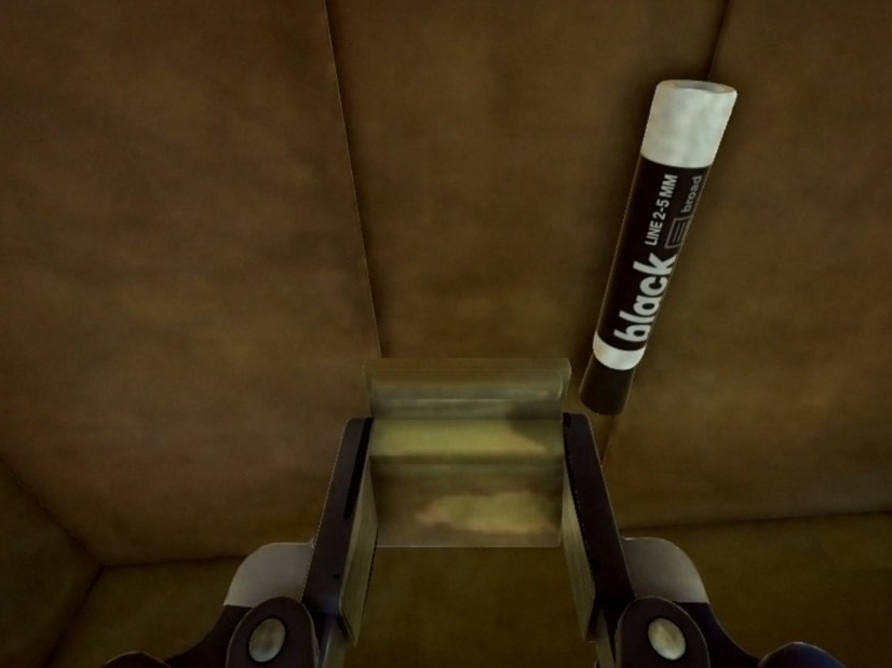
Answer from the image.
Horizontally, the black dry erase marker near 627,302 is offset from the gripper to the right.
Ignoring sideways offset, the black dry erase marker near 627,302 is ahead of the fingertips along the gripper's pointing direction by 0.043 m.
